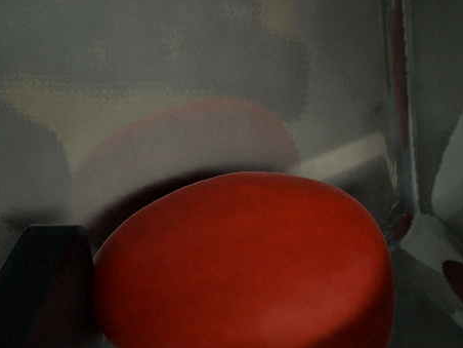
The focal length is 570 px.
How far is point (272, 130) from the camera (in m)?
0.101
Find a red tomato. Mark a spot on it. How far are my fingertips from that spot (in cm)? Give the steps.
Where the fingertips would meet: at (292, 241), depth ≈ 9.0 cm
Red tomato: at (161, 279), depth ≈ 7.9 cm
Forward = object depth - fingertip depth = 7.9 - 9.0 = -1.1 cm
Right of the fingertips ≈ -1.9 cm
Down from the fingertips ≈ 0.4 cm
Straight-line distance = sqrt(forward^2 + right^2 + down^2) = sqrt((-1.1)^2 + (-1.9)^2 + 0.4^2) = 2.2 cm
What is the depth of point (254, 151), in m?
0.101
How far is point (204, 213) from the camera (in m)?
0.083
